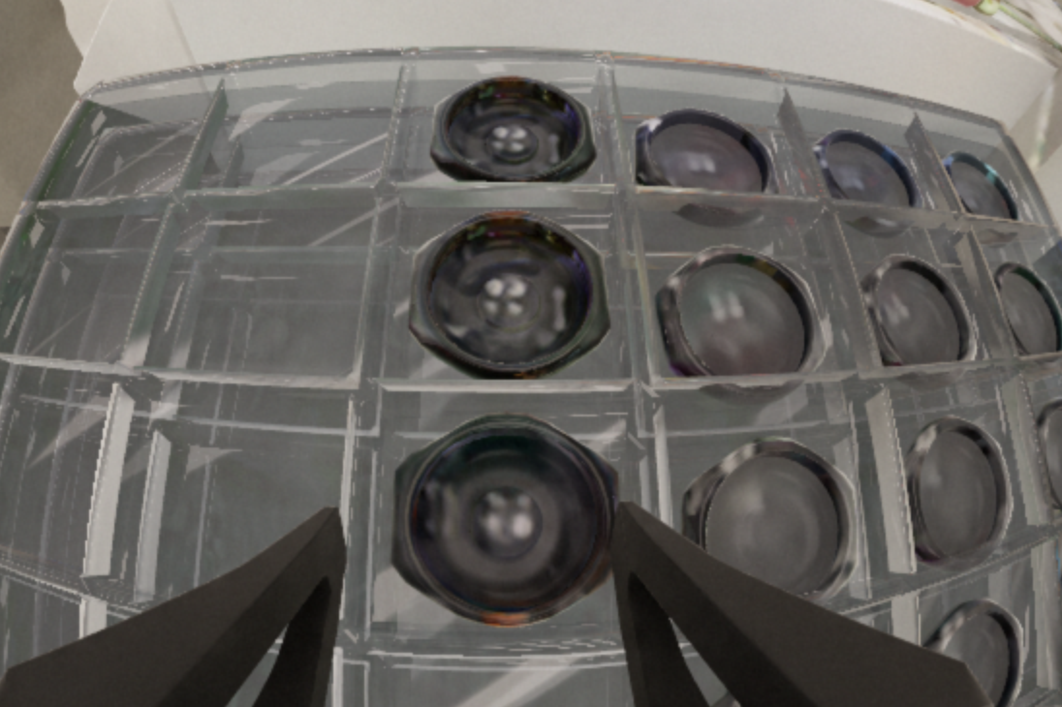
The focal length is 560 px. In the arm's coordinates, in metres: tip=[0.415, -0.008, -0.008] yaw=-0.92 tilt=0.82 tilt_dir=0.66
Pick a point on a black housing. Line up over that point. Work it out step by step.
Black housing: pixel (526, 547)
Where the gripper would land: (478, 537)
Error right in the image ~ 0.011 m
Error up in the image ~ -0.002 m
Image right, in the arm's axes = (cos(yaw), sin(yaw)) = (cos(-0.92), sin(-0.92)) = (0.606, -0.796)
Image up, in the arm's axes = (-sin(yaw), cos(yaw)) = (0.796, 0.606)
Move = error right * image right + error up * image up = 0.011 * (0.606, -0.796) + (-0.002) * (0.796, 0.606) = (0.005, -0.010) m
Goal = tip + move = (0.415, -0.008) + (0.005, -0.010) = (0.420, -0.018) m
Length of the move = sqrt(0.005**2 + (-0.010)**2) = 0.011 m
Lined up already (within 0.02 m)? 0.011 < 0.02, so yes
